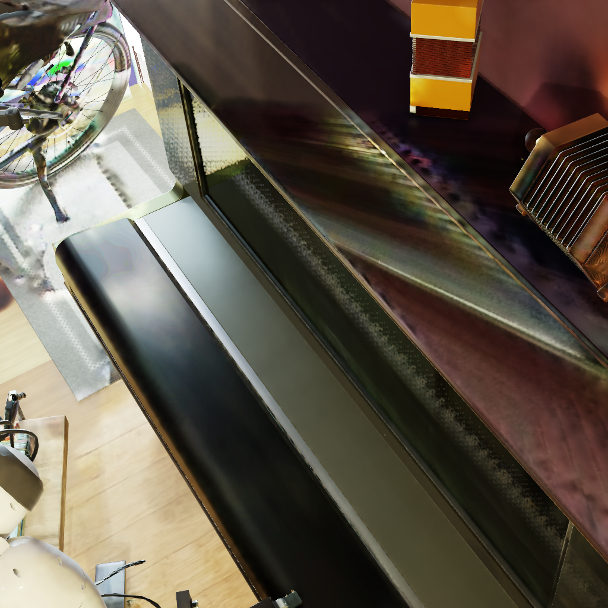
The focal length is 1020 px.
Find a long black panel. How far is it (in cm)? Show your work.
Location: (168, 367)
Edges: (179, 464), (264, 404)
Span in the image = √((264 − 179)² + (464 − 404)²) = 104 px
True span ≈ 19.3 cm
Distance from the camera = focal length × true span ÷ span in the image = 1020 × 19.3 ÷ 104 = 189.3 cm
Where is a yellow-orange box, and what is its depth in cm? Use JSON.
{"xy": [444, 31], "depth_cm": 155.2}
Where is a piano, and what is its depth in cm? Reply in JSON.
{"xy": [567, 443], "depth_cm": 125.4}
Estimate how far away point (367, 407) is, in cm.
182.3
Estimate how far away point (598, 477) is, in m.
1.220
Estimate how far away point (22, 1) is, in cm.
278.2
